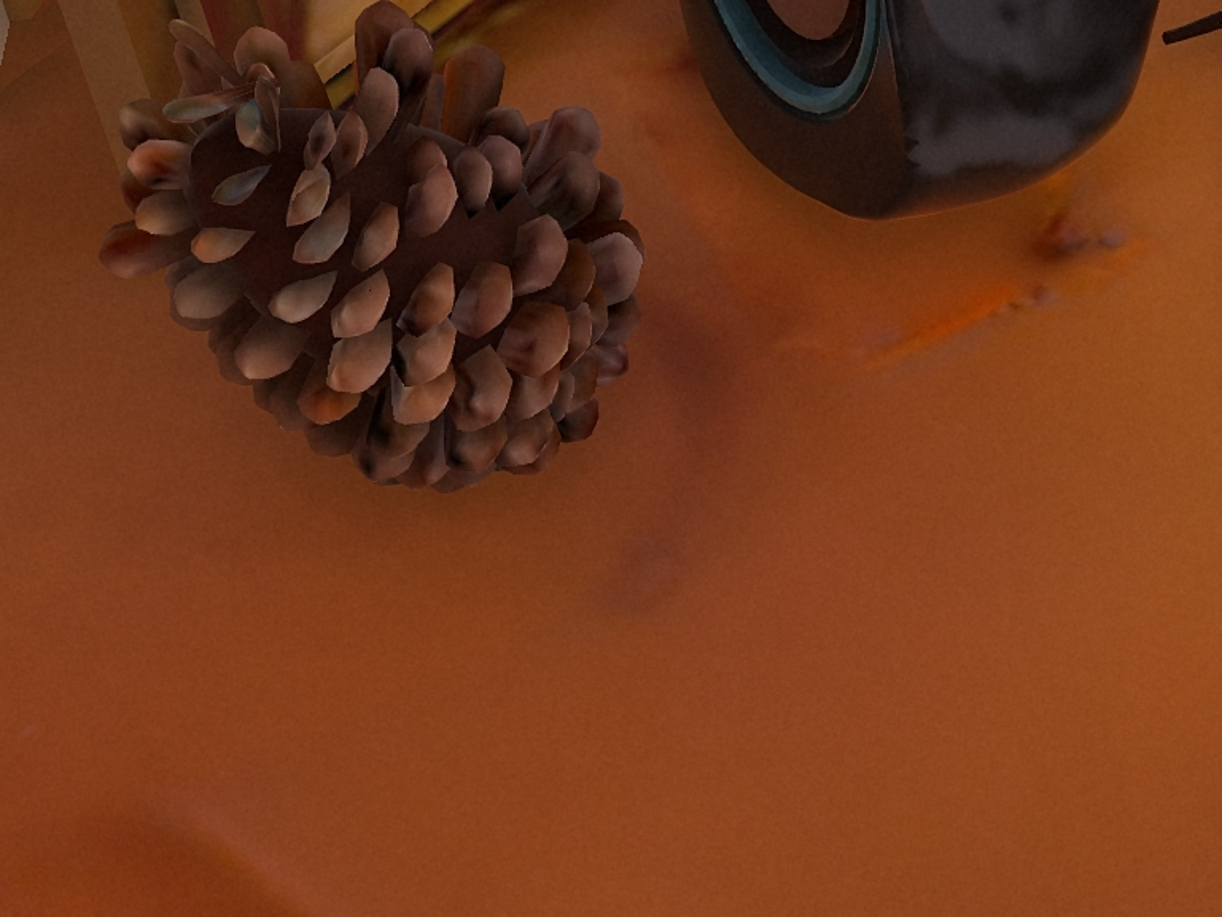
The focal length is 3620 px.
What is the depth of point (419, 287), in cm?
51.8
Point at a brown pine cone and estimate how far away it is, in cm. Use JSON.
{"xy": [284, 210], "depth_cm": 50.3}
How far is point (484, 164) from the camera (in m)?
0.521
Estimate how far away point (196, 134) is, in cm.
51.1
